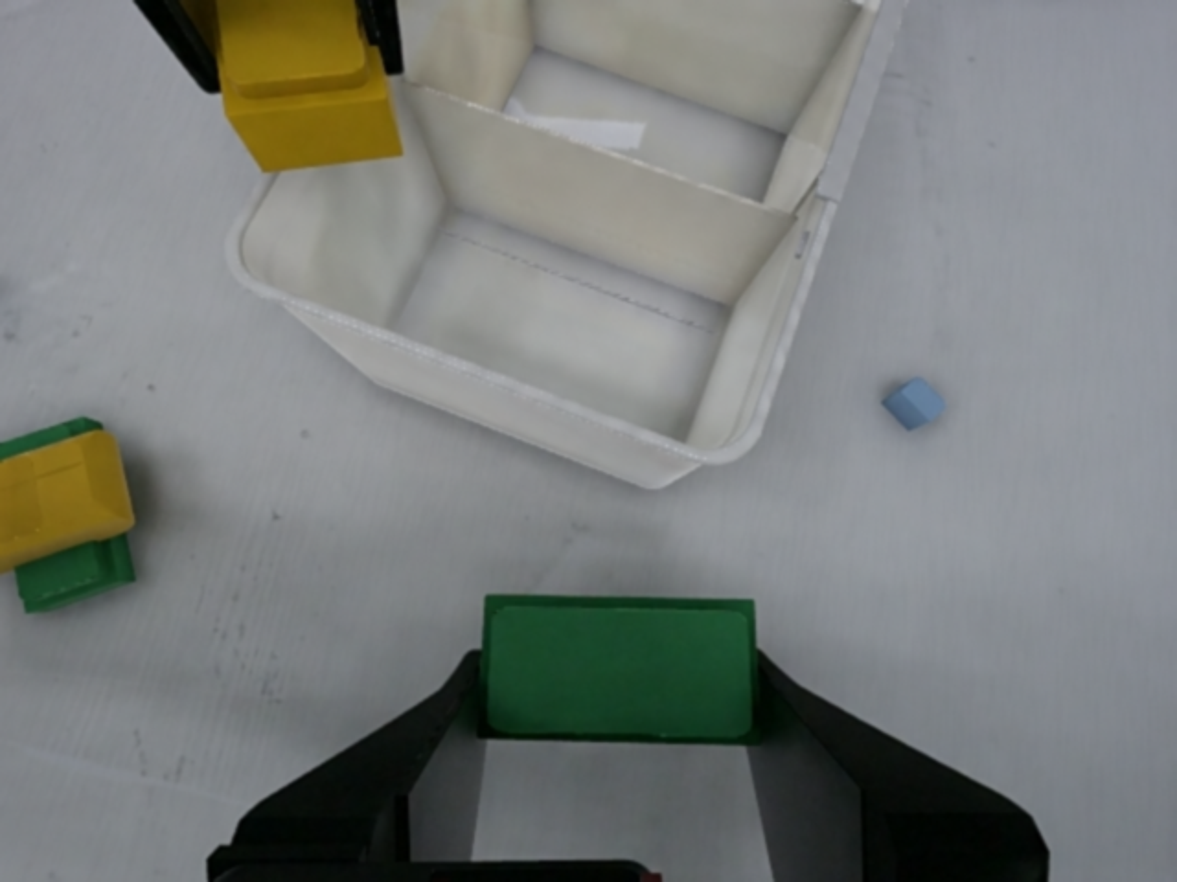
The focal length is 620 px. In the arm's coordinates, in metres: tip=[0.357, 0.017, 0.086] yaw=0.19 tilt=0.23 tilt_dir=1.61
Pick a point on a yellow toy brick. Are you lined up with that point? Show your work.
Yellow toy brick: pixel (46, 500)
Where the gripper would land: (613, 701)
Gap right in the image ≈ -0.182 m
Gap up in the image ≈ 0.056 m
Image right, in the arm's axes = (cos(yaw), sin(yaw)) = (cos(0.19), sin(0.19)) = (0.982, 0.189)
Image up, in the arm's axes = (-sin(yaw), cos(yaw)) = (-0.189, 0.982)
Move = gap right × image right + gap up × image up = -0.182 × (0.982, 0.189) + 0.056 × (-0.189, 0.982) = (-0.189, 0.021) m
New position = tip + move = (0.357, 0.017) + (-0.189, 0.021) = (0.168, 0.038) m
Length of the move = √((-0.189)² + 0.021²) = 0.190 m
Lined up (within 0.02 m)? 0.190 ≥ 0.02, so no
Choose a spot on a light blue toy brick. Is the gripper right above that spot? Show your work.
Light blue toy brick: pixel (918, 408)
Where the gripper would land: (613, 701)
Gap right in the image ≈ 0.120 m
Gap up in the image ≈ 0.096 m
Image right, in the arm's axes = (cos(yaw), sin(yaw)) = (cos(0.19), sin(0.19)) = (0.982, 0.189)
Image up, in the arm's axes = (-sin(yaw), cos(yaw)) = (-0.189, 0.982)
Move = gap right × image right + gap up × image up = 0.120 × (0.982, 0.189) + 0.096 × (-0.189, 0.982) = (0.100, 0.117) m
New position = tip + move = (0.357, 0.017) + (0.100, 0.117) = (0.457, 0.134) m
Length of the move = √(0.100² + 0.117²) = 0.154 m
Lined up (within 0.02 m)? 0.154 ≥ 0.02, so no
